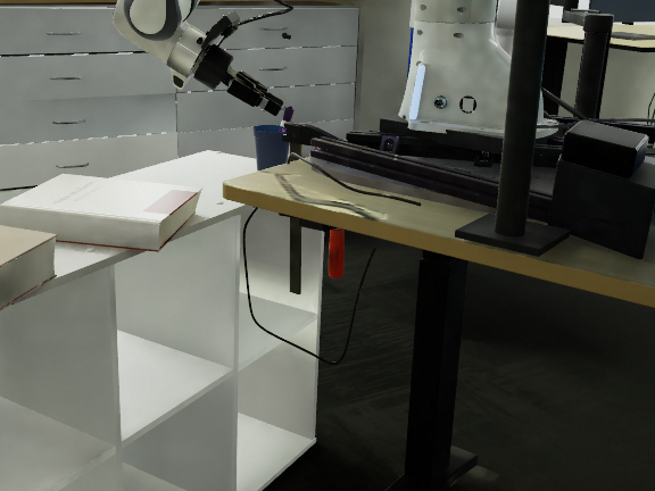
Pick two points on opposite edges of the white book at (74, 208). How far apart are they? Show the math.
Real size: about 26.5 cm
Edges: (5, 202), (187, 220)
Size in the image = sqrt((187 - 5)^2 + (220 - 202)^2) = 183 px
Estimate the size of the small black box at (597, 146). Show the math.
Real size: about 7.9 cm
Edges: (564, 138), (644, 158)
Size in the image = sqrt((644 - 564)^2 + (158 - 138)^2) = 82 px
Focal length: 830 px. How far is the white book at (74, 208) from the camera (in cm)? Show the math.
Depth = focal length * real size / size in the image = 830 * 26.5 / 183 = 120.2 cm
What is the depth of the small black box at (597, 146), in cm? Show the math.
Depth = focal length * real size / size in the image = 830 * 7.9 / 82 = 80.0 cm
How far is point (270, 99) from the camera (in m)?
1.56
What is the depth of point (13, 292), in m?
0.98
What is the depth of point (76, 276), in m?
1.09
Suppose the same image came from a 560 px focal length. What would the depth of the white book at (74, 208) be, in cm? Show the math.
Depth = focal length * real size / size in the image = 560 * 26.5 / 183 = 81.1 cm
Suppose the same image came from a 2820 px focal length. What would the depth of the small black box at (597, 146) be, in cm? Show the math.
Depth = focal length * real size / size in the image = 2820 * 7.9 / 82 = 271.7 cm
